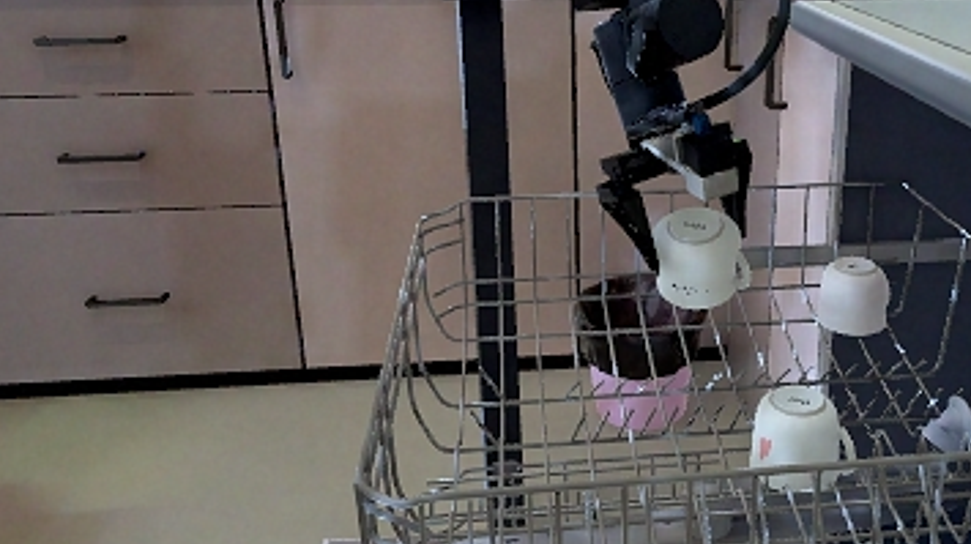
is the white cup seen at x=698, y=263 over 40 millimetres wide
Yes
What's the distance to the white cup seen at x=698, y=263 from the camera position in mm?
Approximately 758 millimetres
